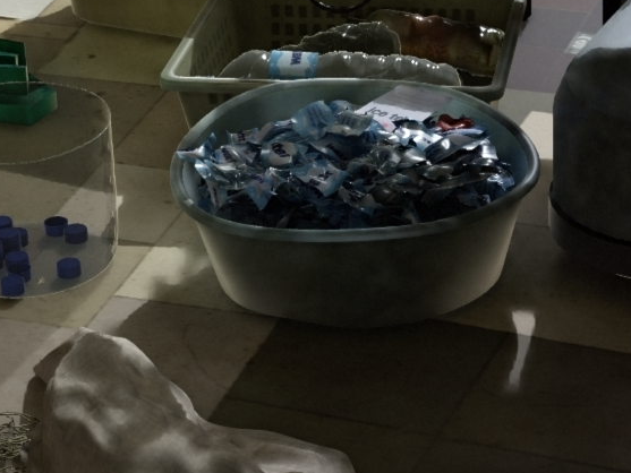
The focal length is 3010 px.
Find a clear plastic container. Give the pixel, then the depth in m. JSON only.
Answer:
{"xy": [15, 221], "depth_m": 3.563}

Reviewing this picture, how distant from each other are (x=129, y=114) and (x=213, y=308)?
569 mm

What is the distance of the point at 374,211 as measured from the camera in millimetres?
3474

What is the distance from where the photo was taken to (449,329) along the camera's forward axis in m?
3.517

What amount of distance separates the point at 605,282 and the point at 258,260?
42.6 cm

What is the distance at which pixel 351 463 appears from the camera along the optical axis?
326.3cm

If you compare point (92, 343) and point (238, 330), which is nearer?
point (92, 343)

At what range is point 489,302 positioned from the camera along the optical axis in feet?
11.717

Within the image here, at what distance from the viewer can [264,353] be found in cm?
348.5

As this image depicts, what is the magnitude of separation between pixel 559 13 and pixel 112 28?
642mm

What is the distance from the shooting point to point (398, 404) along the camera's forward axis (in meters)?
3.370

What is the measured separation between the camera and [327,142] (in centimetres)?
355.1

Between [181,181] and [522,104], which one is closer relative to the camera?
[181,181]

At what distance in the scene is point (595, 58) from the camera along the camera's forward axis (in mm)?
3550

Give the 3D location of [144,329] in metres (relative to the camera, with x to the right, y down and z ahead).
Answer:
(-0.201, 0.110, 3.547)

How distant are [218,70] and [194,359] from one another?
654 millimetres

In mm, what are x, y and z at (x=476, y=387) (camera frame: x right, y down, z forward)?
(181, 170, 3397)

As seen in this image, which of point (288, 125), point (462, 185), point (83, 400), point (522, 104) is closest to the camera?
point (83, 400)
